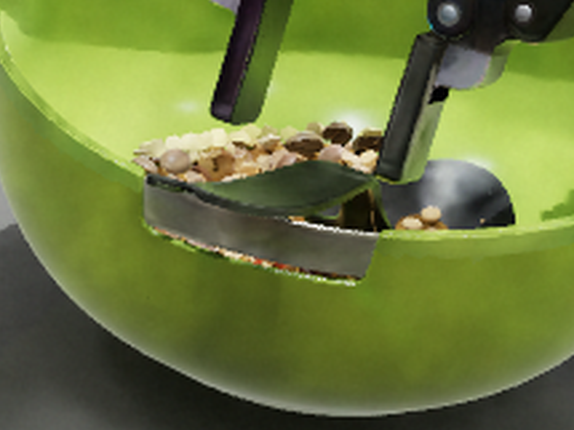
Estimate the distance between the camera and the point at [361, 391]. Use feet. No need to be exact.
4
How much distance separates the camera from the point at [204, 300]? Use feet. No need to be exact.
4
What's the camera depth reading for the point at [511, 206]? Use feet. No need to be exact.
5
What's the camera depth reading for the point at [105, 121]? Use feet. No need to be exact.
5
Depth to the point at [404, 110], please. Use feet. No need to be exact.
4
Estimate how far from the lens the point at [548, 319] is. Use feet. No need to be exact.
4
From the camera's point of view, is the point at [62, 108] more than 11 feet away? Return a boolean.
false
